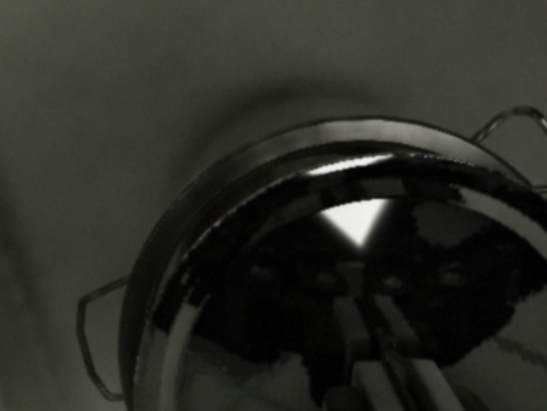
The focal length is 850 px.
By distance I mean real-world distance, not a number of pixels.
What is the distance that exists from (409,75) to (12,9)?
11.9cm

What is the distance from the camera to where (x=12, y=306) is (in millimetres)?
264

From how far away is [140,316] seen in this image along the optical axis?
175 mm

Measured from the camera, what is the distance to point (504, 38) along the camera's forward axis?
0.847 ft

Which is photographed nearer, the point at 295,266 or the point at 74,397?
the point at 295,266

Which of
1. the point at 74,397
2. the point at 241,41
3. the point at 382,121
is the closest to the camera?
the point at 382,121

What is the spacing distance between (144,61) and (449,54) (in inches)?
3.62

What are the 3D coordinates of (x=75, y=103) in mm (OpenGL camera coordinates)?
(-60, 31, -255)

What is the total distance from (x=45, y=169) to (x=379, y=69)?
107 mm

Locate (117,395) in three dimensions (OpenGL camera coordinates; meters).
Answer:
(-0.041, -0.050, -0.218)

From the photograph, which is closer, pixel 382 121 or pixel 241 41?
pixel 382 121

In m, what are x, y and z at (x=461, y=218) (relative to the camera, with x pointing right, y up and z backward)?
(0.036, -0.002, -0.161)

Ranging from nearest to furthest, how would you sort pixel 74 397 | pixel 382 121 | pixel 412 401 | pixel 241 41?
pixel 412 401 < pixel 382 121 < pixel 241 41 < pixel 74 397

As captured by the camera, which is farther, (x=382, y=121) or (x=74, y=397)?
(x=74, y=397)

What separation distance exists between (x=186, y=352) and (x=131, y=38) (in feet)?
0.391

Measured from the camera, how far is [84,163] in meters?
0.260

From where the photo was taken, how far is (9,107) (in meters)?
0.254

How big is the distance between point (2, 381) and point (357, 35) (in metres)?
0.150

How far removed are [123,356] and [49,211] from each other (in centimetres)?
10.0

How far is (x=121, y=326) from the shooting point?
0.176m

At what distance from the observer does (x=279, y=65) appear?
0.840ft

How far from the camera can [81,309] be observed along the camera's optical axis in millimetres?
210

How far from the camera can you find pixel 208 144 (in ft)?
0.827
